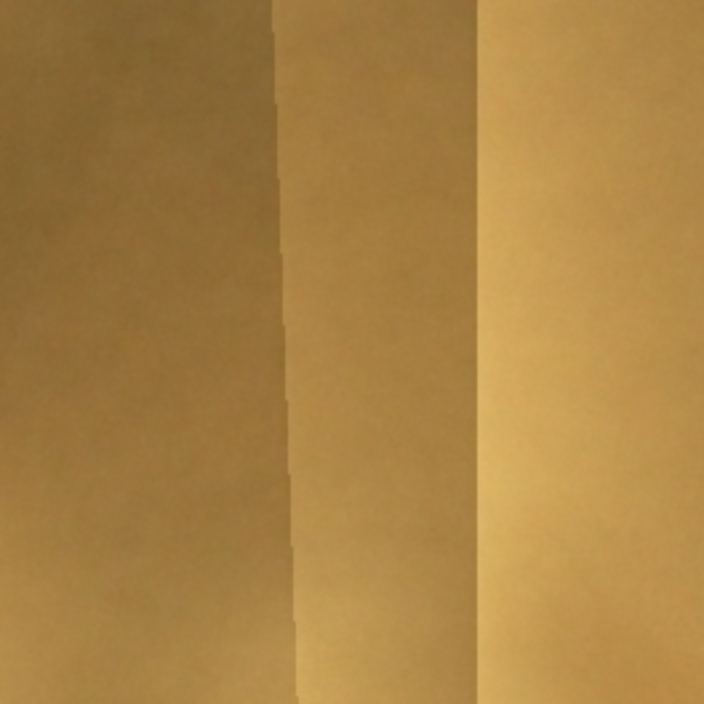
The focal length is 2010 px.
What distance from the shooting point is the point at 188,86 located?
0.100 metres

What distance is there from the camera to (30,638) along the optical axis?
110 millimetres

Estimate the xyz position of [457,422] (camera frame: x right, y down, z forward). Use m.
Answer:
(0.006, 0.004, 0.106)

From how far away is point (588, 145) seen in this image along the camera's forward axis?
0.329 ft

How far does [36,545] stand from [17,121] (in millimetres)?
23

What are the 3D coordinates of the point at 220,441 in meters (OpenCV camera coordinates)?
(-0.007, 0.005, 0.106)

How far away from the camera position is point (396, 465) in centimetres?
10.7

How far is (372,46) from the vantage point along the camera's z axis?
10.0cm

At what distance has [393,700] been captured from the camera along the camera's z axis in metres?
0.112

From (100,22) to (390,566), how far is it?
0.033m

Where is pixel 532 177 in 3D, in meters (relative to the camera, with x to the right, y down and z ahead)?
(0.009, -0.009, 0.101)

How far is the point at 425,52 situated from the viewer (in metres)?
0.100

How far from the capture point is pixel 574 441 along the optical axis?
0.347 ft

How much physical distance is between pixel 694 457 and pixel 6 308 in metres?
0.036

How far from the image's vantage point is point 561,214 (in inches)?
4.01
